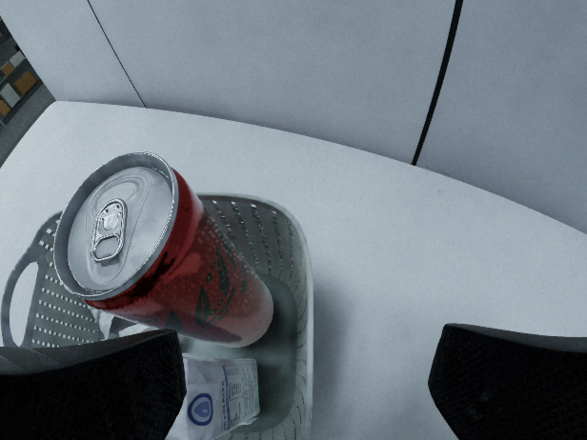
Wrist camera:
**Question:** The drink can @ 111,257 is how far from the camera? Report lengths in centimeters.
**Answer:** 7.2 centimeters.

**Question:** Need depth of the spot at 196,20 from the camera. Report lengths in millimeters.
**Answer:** 212 millimeters.

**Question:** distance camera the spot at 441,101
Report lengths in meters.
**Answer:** 0.184 meters.

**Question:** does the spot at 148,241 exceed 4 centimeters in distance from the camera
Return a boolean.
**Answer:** True

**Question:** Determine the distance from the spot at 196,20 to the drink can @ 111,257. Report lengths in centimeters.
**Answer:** 24.6 centimeters.

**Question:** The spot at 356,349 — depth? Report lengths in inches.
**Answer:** 7.2 inches.

